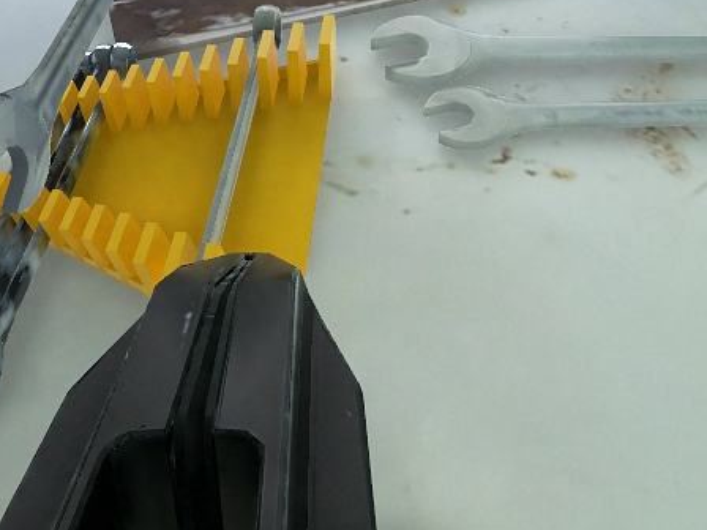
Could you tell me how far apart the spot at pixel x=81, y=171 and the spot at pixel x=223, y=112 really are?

51 mm

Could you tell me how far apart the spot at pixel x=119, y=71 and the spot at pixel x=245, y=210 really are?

71 mm

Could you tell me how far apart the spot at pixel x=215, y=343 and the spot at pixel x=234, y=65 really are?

139 mm

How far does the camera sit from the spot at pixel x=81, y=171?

183 mm

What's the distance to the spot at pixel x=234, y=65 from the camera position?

188 mm

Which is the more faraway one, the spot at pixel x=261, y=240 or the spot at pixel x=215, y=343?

the spot at pixel x=261, y=240

